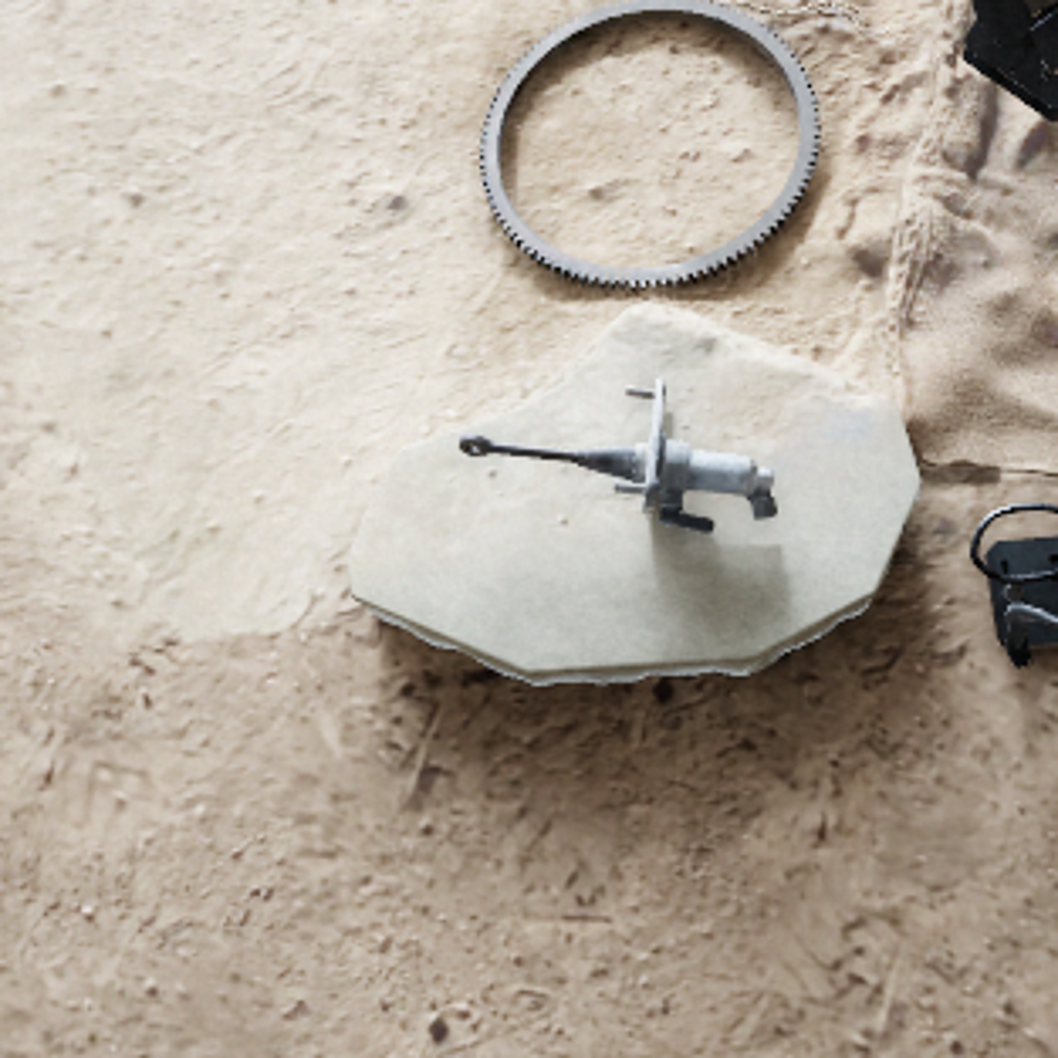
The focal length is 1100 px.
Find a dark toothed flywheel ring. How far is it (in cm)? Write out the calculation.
Position in the image: (532, 69)
Endpoints: (480, 141), (818, 141)
Apparent size = 818 - 480 = 338 px
Real size: about 24.8 cm
Distance from the camera = focal length * real size / apparent size = 1100 * 24.8 / 338 = 80.7 cm
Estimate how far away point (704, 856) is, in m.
0.675
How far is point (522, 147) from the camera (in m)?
0.828
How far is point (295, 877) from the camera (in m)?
0.703
